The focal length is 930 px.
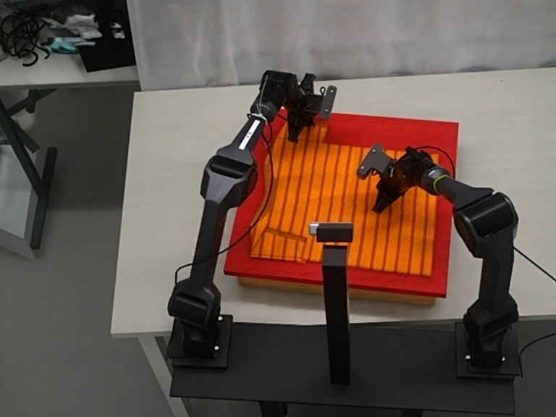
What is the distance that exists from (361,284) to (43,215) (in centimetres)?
146.0

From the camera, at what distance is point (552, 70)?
2383mm

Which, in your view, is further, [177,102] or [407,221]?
[177,102]

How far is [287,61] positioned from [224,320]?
71.8 centimetres

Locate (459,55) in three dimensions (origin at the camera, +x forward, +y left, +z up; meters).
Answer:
(2.350, -0.459, 0.388)

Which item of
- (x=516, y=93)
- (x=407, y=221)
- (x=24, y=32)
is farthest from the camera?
(x=24, y=32)

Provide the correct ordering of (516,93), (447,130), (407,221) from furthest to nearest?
(516,93) > (447,130) > (407,221)

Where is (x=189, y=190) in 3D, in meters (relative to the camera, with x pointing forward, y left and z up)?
(2.263, 0.216, 0.043)

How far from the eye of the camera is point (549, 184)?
2192mm

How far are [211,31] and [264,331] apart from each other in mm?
759

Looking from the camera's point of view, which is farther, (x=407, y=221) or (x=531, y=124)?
(x=531, y=124)

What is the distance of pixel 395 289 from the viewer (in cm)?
196.5

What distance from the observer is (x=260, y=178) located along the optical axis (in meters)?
2.15

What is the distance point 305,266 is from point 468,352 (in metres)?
0.39

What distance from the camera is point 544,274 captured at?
2.06m

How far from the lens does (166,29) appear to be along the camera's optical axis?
2.27m

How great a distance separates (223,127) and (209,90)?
5.28 inches

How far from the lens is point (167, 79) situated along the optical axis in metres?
2.42

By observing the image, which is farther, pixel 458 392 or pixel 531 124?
pixel 531 124

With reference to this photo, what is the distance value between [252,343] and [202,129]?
0.62 metres

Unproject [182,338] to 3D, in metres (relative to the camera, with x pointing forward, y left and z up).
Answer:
(2.009, 0.208, -0.281)

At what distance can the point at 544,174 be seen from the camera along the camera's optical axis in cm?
221.0

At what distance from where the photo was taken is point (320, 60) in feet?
7.76
